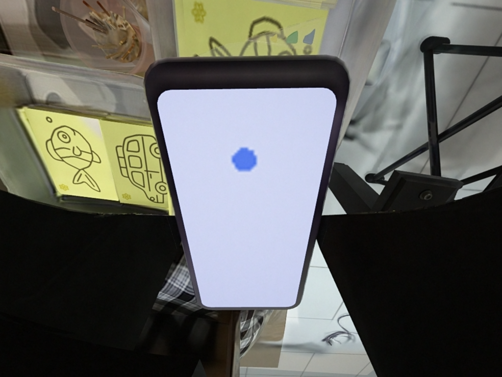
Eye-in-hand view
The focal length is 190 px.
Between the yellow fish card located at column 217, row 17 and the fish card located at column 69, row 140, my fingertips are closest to the yellow fish card.
